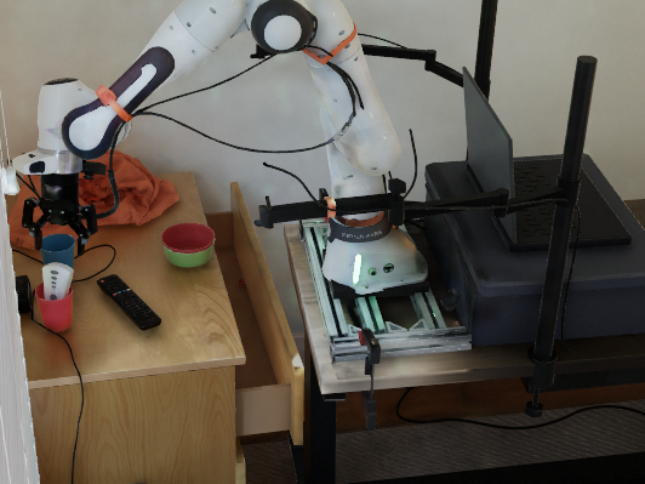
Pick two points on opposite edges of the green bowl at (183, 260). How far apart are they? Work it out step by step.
Real size: about 10.1 cm
Edge pixels: (166, 256), (212, 252)
Size in pixels = sqrt((212 - 166)^2 + (256 - 252)^2) = 46 px
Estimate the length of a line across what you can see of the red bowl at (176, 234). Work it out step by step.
Real size: about 11.8 cm
Edge pixels: (161, 238), (214, 238)
Size in pixels = 214 - 161 = 53 px
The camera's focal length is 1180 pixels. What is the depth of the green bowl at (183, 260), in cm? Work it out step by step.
Depth = focal length * real size / size in pixels = 1180 * 10.1 / 46 = 259.1 cm
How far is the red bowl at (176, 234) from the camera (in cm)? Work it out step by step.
Depth = focal length * real size / size in pixels = 1180 * 11.8 / 53 = 262.7 cm
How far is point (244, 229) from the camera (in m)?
2.888
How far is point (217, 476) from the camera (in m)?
2.483
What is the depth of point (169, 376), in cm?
232.9
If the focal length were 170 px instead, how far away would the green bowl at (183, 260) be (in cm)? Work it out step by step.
Depth = focal length * real size / size in pixels = 170 * 10.1 / 46 = 37.3 cm
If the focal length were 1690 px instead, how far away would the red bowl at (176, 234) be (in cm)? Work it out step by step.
Depth = focal length * real size / size in pixels = 1690 * 11.8 / 53 = 376.3 cm
